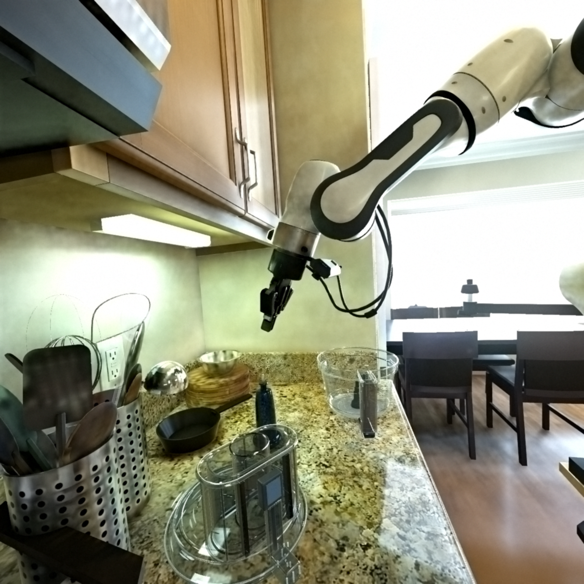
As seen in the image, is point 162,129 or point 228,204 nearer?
point 162,129

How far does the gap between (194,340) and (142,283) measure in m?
0.307

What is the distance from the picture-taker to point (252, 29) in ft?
2.412

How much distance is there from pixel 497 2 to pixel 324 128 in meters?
1.226

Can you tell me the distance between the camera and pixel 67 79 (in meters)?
0.155

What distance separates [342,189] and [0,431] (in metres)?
0.499

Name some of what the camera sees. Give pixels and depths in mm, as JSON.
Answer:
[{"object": "clear food processor bowl", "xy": [359, 371], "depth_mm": 655}, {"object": "wooden spoon", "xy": [79, 444], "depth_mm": 320}, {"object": "clear food processor lid", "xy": [210, 508], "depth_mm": 340}, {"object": "dark turner", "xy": [46, 407], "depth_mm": 353}, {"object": "blue food processor blade", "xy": [263, 415], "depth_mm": 606}, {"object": "small black skillet", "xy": [190, 425], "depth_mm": 724}]

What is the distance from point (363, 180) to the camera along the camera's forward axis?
418 millimetres

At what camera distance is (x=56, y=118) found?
0.188 meters

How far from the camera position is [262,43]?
829 millimetres

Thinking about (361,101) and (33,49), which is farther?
(361,101)

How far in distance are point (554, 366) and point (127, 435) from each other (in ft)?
7.009

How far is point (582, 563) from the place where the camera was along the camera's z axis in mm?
1166

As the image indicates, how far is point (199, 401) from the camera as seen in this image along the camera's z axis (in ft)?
2.639

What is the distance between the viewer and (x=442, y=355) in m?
1.766

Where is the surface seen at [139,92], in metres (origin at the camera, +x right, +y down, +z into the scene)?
(-0.104, -0.136, 0.193)

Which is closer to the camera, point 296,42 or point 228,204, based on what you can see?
point 228,204

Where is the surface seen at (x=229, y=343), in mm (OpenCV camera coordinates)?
(-226, 186, 1028)
